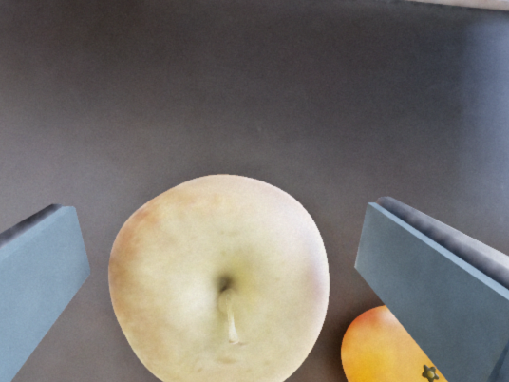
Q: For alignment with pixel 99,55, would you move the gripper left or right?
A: Left
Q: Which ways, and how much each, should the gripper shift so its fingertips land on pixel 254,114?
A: Right: 0.019 m, up: 0.029 m, forward: 0.093 m
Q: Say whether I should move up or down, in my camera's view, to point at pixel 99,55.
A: Up
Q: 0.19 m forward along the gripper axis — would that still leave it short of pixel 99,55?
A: No
